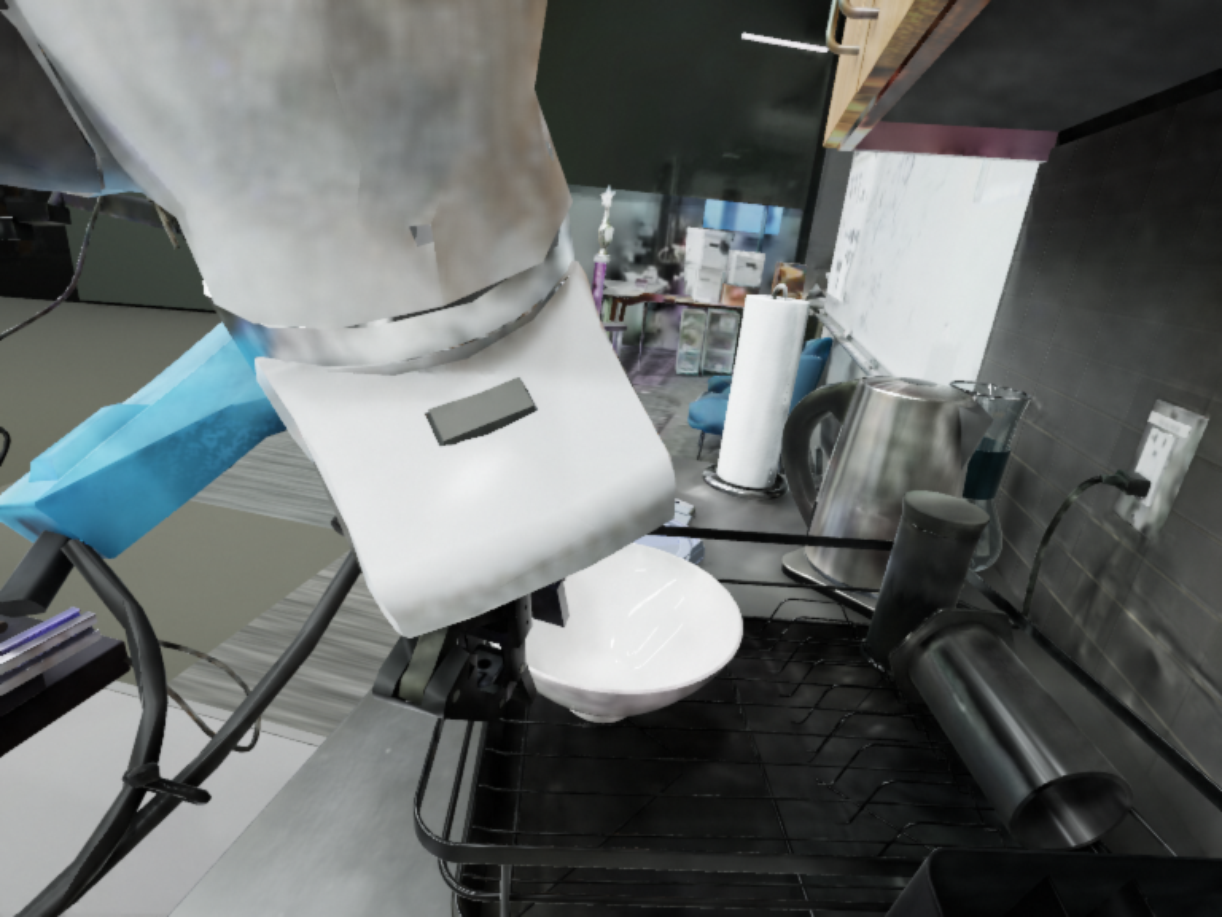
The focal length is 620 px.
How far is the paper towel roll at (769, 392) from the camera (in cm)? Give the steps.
Physical size ~ 8.9 cm
Endpoints: (732, 386), (792, 396)
Apparent size = sqrt((792 - 732)**2 + (396 - 386)**2) = 61 px
Distance from the camera = focal length * physical size / apparent size = 620 * 8.9 / 61 = 90.5 cm
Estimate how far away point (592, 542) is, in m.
0.122
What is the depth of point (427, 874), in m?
0.363
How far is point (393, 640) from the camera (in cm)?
190.4
